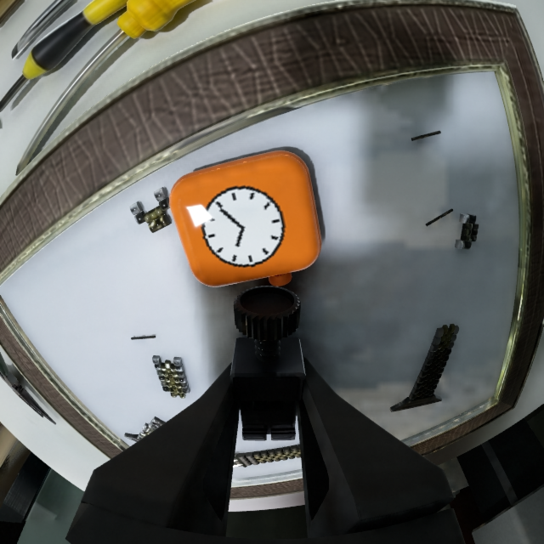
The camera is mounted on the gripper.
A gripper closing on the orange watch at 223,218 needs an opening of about 3.8cm.
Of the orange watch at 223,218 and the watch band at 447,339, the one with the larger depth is the watch band.
